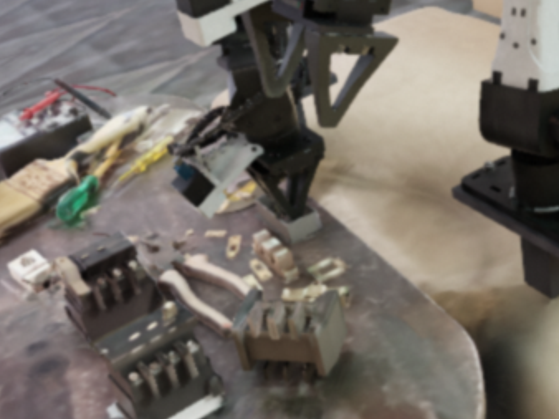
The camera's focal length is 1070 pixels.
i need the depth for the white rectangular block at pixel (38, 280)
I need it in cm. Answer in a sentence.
The camera is 116.2 centimetres from the white rectangular block at pixel (38, 280).
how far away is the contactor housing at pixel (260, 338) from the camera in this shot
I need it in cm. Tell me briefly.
93.6 centimetres from the camera.
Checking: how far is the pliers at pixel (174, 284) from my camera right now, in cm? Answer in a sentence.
The camera is 109.4 centimetres from the pliers at pixel (174, 284).
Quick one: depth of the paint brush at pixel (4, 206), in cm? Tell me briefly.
129.7 centimetres from the camera.
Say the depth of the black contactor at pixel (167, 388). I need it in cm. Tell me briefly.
About 91.5 centimetres.
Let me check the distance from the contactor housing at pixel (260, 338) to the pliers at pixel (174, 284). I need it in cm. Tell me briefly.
Roughly 18.5 centimetres.
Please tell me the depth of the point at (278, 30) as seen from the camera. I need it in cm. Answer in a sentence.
The camera is 97.3 centimetres from the point at (278, 30).
